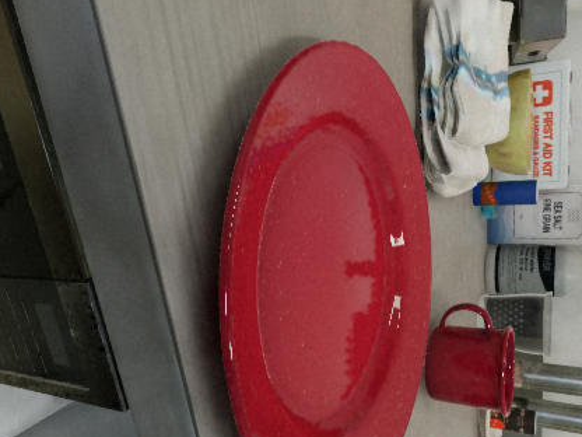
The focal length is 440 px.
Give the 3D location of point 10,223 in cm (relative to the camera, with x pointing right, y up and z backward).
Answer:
(-16.8, -0.4, -29.5)

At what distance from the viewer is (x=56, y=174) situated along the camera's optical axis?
0.260 m

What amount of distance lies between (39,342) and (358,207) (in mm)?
232

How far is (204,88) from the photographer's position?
18.3 cm

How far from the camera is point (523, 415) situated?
0.692 meters

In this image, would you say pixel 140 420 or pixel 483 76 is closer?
pixel 140 420

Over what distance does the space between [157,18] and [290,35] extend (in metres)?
0.087

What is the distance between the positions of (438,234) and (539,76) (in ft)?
1.241

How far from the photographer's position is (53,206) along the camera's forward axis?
10.45 inches

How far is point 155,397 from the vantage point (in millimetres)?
181

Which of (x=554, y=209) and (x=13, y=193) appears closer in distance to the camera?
(x=13, y=193)

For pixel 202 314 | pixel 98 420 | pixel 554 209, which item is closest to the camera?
pixel 202 314

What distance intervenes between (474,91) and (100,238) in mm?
363

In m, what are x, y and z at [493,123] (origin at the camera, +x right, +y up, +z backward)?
(0.215, 0.100, -0.456)

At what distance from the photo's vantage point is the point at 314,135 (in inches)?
9.79

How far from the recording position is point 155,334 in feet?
0.559

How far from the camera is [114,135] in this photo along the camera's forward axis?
15.5 cm

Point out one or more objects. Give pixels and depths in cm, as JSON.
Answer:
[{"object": "spray bottle", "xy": [537, 261], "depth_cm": 71.3}, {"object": "white cloth", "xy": [474, 2], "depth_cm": 39.1}, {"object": "red plate", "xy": [305, 195], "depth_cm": 23.9}, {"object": "silver cylinder", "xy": [579, 385], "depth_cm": 69.2}, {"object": "folded towel", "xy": [458, 167], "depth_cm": 39.0}, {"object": "red mug", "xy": [462, 367], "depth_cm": 40.8}]
